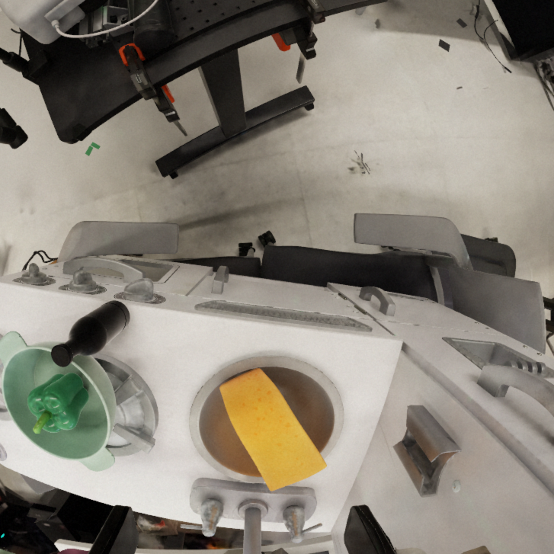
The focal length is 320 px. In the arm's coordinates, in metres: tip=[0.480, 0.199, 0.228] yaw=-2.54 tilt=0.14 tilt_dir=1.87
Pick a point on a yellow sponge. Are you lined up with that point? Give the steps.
Yellow sponge: pixel (286, 459)
Spot straight below the gripper: (247, 347)
Error right in the picture ≈ 0.037 m
Error up in the picture ≈ -0.085 m
Picture right, in the arm's axes = (cos(yaw), sin(yaw)) = (cos(-2.54), sin(-2.54)) = (-0.824, -0.566)
Picture up, in the arm's axes = (-sin(yaw), cos(yaw)) = (0.566, -0.824)
Move = error right · picture right + error up · picture up = 0.037 · (-0.824, -0.566) + (-0.085) · (0.566, -0.824) = (-0.079, 0.049) m
Goal = tip + move = (0.480, 0.199) + (-0.079, 0.049) = (0.401, 0.248) m
Length of the move = √((-0.079)² + 0.049²) = 0.093 m
Lined up (within 0.02 m)? 0.093 ≥ 0.02, so no
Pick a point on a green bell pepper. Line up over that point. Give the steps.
Green bell pepper: pixel (65, 405)
Spot straight below the gripper: (247, 347)
Error right in the picture ≈ -0.152 m
Error up in the picture ≈ -0.028 m
Picture right, in the arm's axes = (cos(yaw), sin(yaw)) = (cos(-2.54), sin(-2.54)) = (-0.824, -0.566)
Picture up, in the arm's axes = (-sin(yaw), cos(yaw)) = (0.566, -0.824)
Move = error right · picture right + error up · picture up = -0.152 · (-0.824, -0.566) + (-0.028) · (0.566, -0.824) = (0.109, 0.109) m
Goal = tip + move = (0.480, 0.199) + (0.109, 0.109) = (0.589, 0.308) m
Length of the move = √(0.109² + 0.109²) = 0.154 m
Lined up already (within 0.02 m)? 0.154 ≥ 0.02, so no
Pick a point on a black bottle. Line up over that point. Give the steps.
Black bottle: pixel (86, 340)
Spot straight below the gripper: (247, 347)
Error right in the picture ≈ -0.121 m
Error up in the picture ≈ 0.032 m
Picture right, in the arm's axes = (cos(yaw), sin(yaw)) = (cos(-2.54), sin(-2.54)) = (-0.824, -0.566)
Picture up, in the arm's axes = (-sin(yaw), cos(yaw)) = (0.566, -0.824)
Move = error right · picture right + error up · picture up = -0.121 · (-0.824, -0.566) + 0.032 · (0.566, -0.824) = (0.118, 0.042) m
Goal = tip + move = (0.480, 0.199) + (0.118, 0.042) = (0.598, 0.241) m
Length of the move = √(0.118² + 0.042²) = 0.125 m
Lined up already (within 0.02 m)? 0.125 ≥ 0.02, so no
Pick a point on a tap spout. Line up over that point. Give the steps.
Tap spout: pixel (251, 539)
Spot straight below the gripper: (247, 347)
Error right in the picture ≈ 0.008 m
Error up in the picture ≈ -0.200 m
Picture right, in the arm's axes = (cos(yaw), sin(yaw)) = (cos(-2.54), sin(-2.54)) = (-0.824, -0.566)
Picture up, in the arm's axes = (-sin(yaw), cos(yaw)) = (0.566, -0.824)
Move = error right · picture right + error up · picture up = 0.008 · (-0.824, -0.566) + (-0.200) · (0.566, -0.824) = (-0.120, 0.160) m
Goal = tip + move = (0.480, 0.199) + (-0.120, 0.160) = (0.360, 0.359) m
Length of the move = √((-0.120)² + 0.160²) = 0.200 m
Lined up already (within 0.02 m)? 0.200 ≥ 0.02, so no
